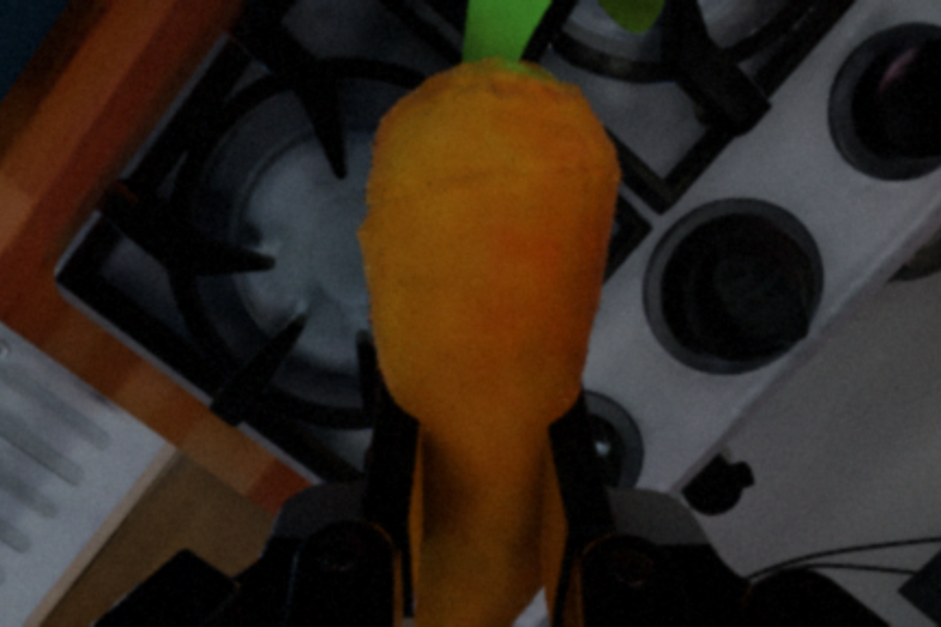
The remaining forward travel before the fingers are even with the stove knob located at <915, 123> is 10.4cm.
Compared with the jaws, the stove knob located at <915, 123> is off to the right.
